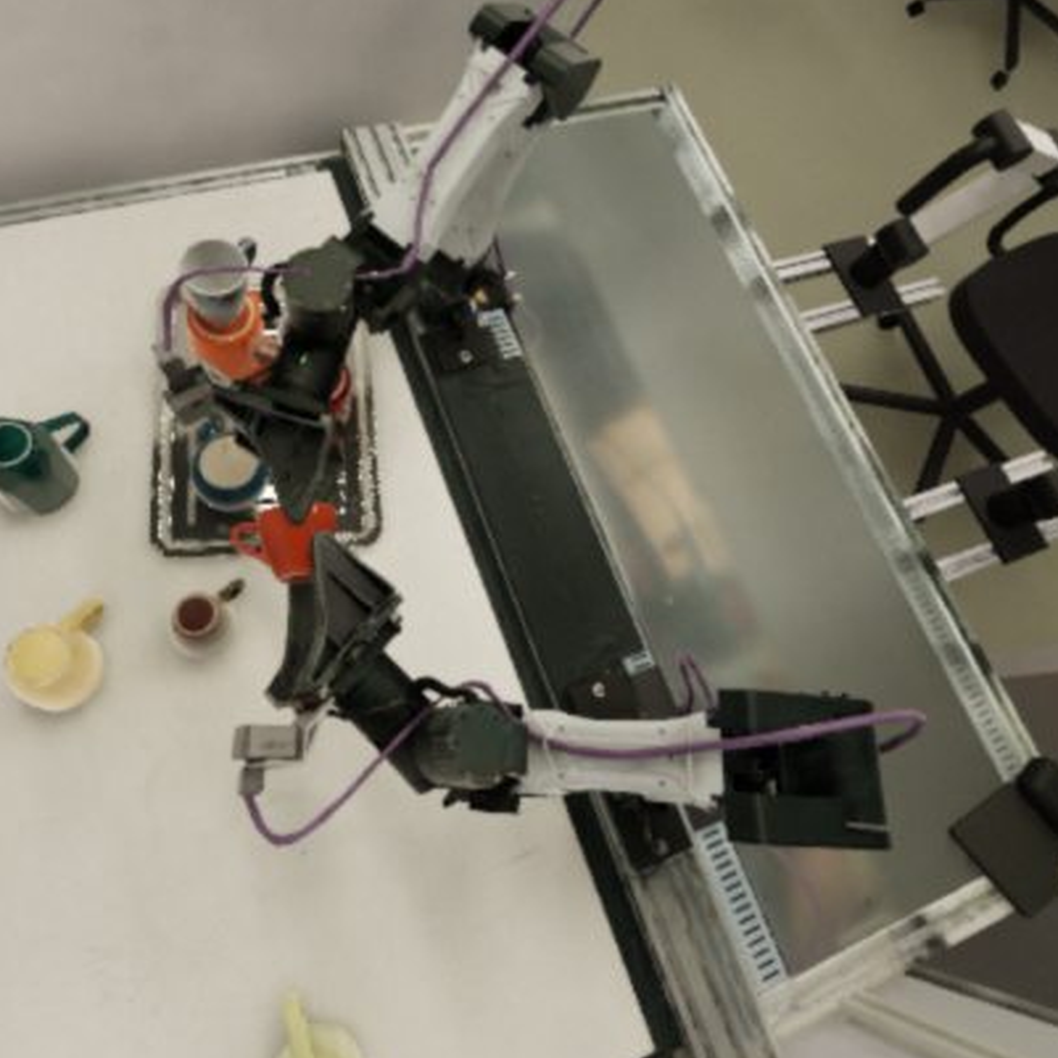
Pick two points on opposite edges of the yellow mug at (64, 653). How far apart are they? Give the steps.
Actual span ≈ 8.6 cm
Opposite edges: (5, 653), (100, 653)
Apparent span = 100 − 5 = 95 px
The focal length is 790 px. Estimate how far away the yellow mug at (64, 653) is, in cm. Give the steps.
Depth = focal length × actual span ÷ apparent span = 790 × 8.6 ÷ 95 = 71.5 cm
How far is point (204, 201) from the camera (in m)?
1.052
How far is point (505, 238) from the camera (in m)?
1.109
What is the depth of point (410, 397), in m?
1.001
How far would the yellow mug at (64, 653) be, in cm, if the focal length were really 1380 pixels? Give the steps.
Depth = focal length × actual span ÷ apparent span = 1380 × 8.6 ÷ 95 = 124.9 cm
